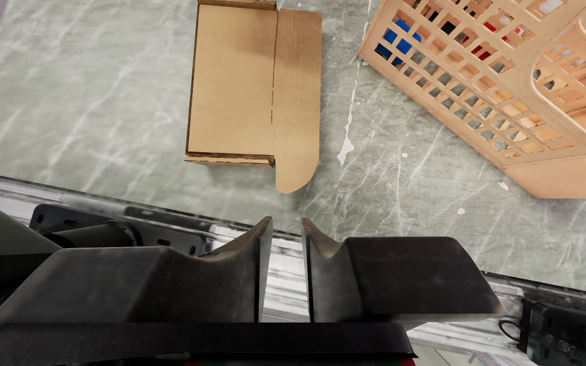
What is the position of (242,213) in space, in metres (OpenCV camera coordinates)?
(-0.067, 0.041, 0.244)

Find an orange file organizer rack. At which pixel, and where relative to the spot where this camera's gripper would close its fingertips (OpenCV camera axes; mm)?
(561, 169), offset (302, -39, 62)

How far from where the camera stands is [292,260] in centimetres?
24.0

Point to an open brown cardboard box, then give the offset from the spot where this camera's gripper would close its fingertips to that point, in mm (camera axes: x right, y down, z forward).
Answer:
(281, 43), offset (-8, -184, 68)

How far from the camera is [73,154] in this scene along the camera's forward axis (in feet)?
0.803

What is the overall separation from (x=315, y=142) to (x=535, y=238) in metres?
0.331

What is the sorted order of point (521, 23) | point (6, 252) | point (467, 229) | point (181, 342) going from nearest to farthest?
point (181, 342) < point (6, 252) < point (521, 23) < point (467, 229)

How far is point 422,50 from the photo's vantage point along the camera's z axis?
7.98 inches

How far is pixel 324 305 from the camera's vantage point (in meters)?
0.064

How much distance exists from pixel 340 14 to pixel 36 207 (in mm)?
463

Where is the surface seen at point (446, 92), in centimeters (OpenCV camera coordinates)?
(18.5, -10.9, 22.1)

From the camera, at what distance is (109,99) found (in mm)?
251

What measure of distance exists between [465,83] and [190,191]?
13.77 inches

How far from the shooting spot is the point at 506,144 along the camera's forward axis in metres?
0.258

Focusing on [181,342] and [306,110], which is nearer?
[181,342]

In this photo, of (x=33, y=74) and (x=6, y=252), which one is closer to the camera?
(x=6, y=252)

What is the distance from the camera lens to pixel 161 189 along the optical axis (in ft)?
0.800

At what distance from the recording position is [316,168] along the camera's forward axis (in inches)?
9.85

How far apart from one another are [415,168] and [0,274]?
0.365 m
